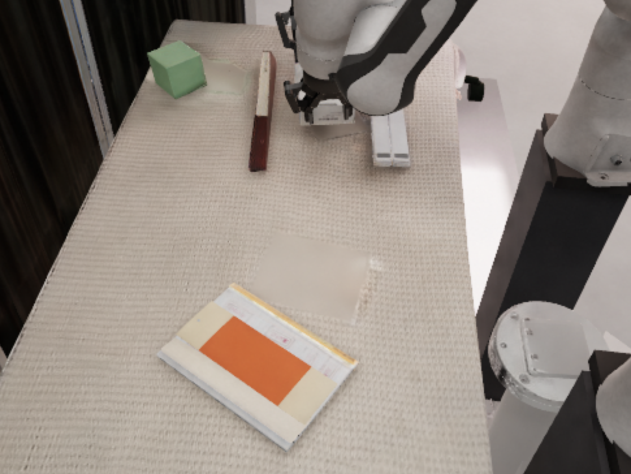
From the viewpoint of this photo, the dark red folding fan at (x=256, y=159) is 109.3 cm away.
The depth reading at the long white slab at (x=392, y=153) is 110.3 cm.
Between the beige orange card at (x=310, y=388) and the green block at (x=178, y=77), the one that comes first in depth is the beige orange card.
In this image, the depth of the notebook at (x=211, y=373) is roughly 82.0 cm.
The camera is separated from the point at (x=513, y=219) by 129.9 cm.
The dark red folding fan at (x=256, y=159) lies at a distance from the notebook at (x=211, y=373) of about 40.2 cm.
